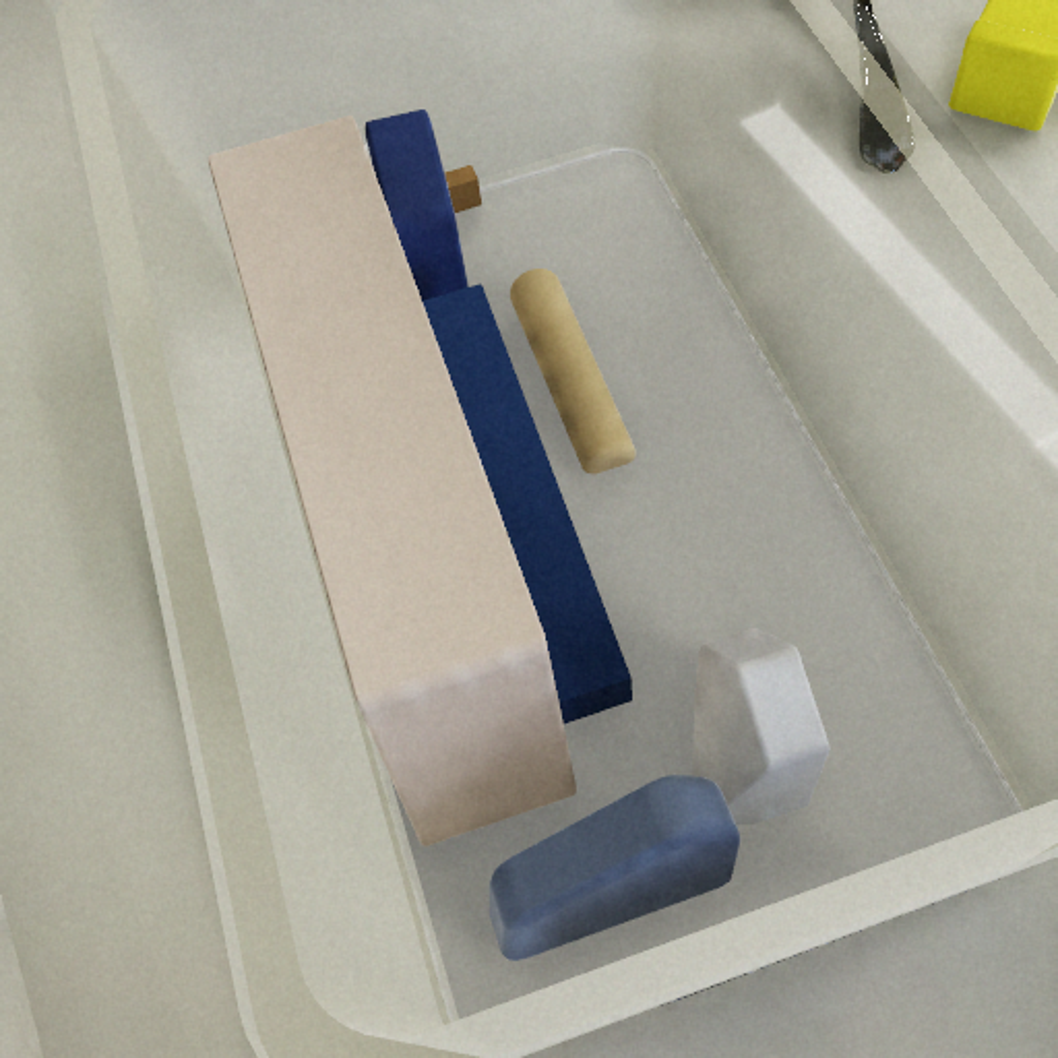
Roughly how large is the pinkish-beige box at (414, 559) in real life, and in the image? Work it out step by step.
True span ~ 20.5 cm
Edge pixels: (273, 136), (501, 820)
Span in pixels = sqrt((501 - 273)**2 + (820 - 136)**2) = 721 px
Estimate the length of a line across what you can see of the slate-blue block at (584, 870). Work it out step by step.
True span ~ 6.1 cm
Edge pixels: (489, 906), (733, 816)
Span in pixels = sqrt((733 - 489)**2 + (906 - 816)**2) = 260 px
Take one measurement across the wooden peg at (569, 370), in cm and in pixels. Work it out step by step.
True span ~ 1.7 cm
Edge pixels: (545, 381), (594, 360)
Span in pixels = sqrt((594 - 545)**2 + (381 - 360)**2) = 53 px
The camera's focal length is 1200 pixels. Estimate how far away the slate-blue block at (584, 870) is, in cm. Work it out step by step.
Depth = focal length * true span / span in pixels = 1200 * 6.1 / 260 = 28.2 cm
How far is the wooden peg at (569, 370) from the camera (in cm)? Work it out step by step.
Depth = focal length * true span / span in pixels = 1200 * 1.7 / 53 = 38.5 cm
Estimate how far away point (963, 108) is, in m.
0.452
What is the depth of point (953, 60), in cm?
46.9
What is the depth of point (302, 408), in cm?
30.6
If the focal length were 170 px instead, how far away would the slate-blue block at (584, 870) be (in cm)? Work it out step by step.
Depth = focal length * true span / span in pixels = 170 * 6.1 / 260 = 4.0 cm
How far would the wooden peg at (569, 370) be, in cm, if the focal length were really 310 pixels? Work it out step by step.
Depth = focal length * true span / span in pixels = 310 * 1.7 / 53 = 9.9 cm
